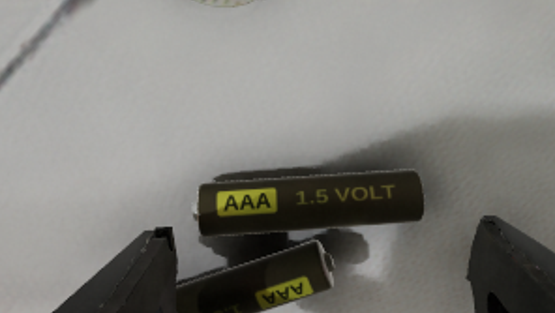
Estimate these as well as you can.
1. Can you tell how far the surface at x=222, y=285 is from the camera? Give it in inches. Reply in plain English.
Its depth is about 4.3 inches.
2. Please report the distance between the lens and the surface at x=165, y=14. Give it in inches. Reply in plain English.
Looks like 3.7 inches.
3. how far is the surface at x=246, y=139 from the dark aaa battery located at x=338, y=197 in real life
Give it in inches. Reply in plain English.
That's roughly 0.8 inches.
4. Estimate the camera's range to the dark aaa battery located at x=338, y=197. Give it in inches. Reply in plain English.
About 3.9 inches.
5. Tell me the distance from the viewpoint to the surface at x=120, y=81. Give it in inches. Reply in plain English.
The camera is 3.9 inches from the surface at x=120, y=81.
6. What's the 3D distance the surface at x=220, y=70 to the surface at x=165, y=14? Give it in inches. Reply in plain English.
0.5 inches or so.
